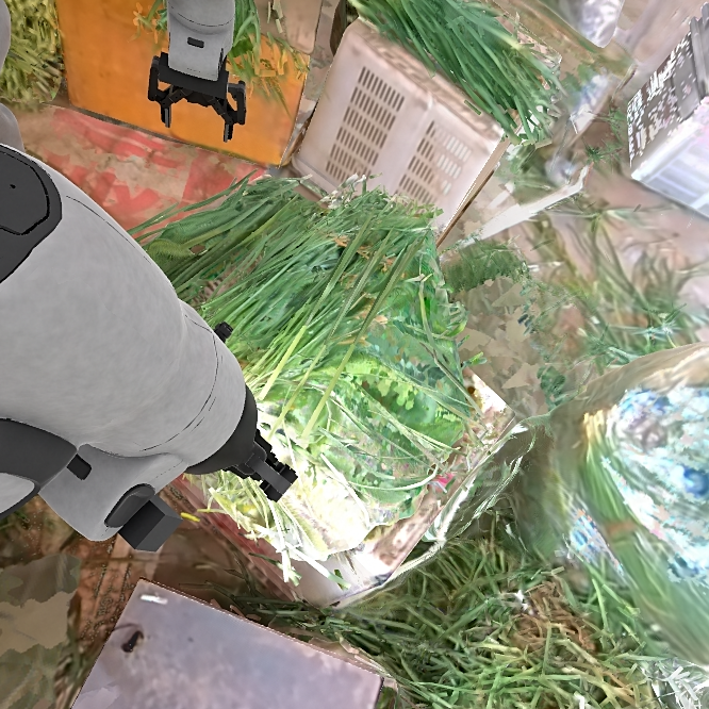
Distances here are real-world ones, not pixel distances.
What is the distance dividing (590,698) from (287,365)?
0.708 meters

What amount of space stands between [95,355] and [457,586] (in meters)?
0.977

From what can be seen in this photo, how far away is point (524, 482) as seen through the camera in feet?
3.552

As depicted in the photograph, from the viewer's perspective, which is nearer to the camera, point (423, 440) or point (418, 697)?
point (423, 440)

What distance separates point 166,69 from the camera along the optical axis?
2.668ft

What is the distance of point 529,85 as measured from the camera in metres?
1.315

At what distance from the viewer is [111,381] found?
21.6 centimetres

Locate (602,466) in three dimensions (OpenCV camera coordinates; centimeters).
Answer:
(45.3, 20.8, 98.1)

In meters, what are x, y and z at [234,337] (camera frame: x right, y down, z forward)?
(-0.141, -0.015, 0.668)

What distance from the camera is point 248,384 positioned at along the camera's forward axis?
0.622 metres

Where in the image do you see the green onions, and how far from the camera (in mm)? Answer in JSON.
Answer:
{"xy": [427, 3], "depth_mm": 1209}

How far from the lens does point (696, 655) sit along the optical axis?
87.2 centimetres

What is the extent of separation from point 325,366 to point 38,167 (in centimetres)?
46.9

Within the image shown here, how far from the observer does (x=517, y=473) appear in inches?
42.34

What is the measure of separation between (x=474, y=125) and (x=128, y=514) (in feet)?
3.664

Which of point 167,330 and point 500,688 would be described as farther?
point 500,688

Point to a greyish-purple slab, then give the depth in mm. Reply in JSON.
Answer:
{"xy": [205, 701], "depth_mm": 649}

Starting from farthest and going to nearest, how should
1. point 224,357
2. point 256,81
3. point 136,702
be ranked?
1. point 256,81
2. point 136,702
3. point 224,357

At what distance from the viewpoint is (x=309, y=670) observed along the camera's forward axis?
701 millimetres
